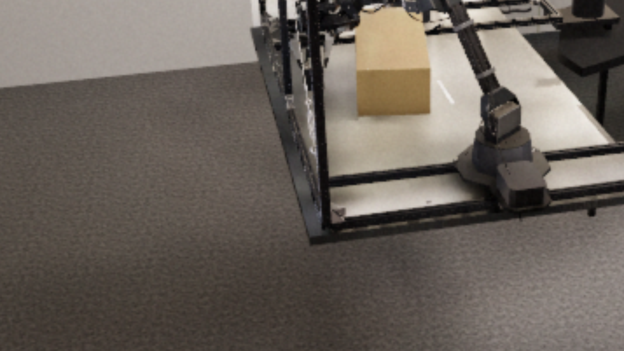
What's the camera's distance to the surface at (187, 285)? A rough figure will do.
Depth: 3.4 metres.

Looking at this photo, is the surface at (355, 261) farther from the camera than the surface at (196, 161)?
no

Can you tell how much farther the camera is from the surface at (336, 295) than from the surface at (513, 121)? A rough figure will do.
Close to 1.0 metres.

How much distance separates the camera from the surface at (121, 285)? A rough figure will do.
Roughly 3.4 metres.

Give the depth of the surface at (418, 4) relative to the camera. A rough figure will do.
The depth is 2.4 metres.

